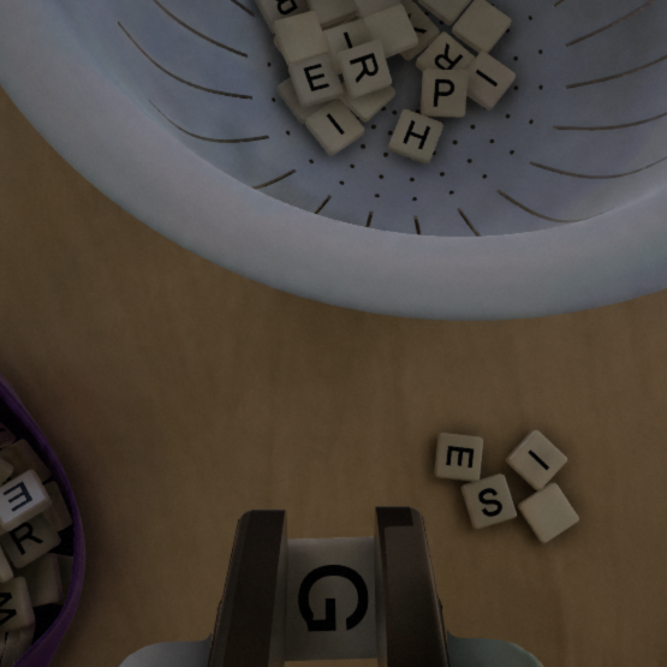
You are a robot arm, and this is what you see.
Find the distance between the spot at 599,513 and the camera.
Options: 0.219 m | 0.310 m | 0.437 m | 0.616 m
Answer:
0.310 m
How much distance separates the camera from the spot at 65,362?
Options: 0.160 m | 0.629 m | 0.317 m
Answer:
0.317 m
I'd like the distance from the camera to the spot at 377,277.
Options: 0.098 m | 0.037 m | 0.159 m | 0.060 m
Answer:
0.159 m
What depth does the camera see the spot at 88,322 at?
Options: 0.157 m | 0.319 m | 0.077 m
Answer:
0.319 m
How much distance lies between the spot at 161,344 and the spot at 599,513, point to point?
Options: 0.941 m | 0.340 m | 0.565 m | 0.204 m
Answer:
0.204 m
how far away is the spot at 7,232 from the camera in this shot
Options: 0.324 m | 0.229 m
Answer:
0.324 m
